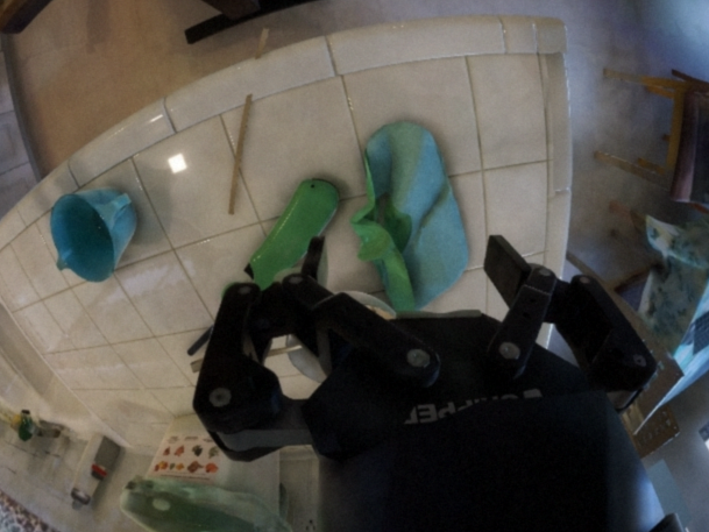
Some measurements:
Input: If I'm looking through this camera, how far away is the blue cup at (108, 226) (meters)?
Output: The blue cup at (108, 226) sits about 0.22 meters away.
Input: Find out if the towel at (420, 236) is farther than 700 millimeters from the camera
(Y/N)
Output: N
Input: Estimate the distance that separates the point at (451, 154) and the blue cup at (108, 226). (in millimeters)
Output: Straight line: 324 millimeters.
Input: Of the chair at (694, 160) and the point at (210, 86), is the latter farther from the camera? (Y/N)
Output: N
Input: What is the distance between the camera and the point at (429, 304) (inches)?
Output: Its depth is about 14 inches.
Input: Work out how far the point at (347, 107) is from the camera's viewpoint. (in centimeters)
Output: The camera is 25 centimeters from the point at (347, 107).
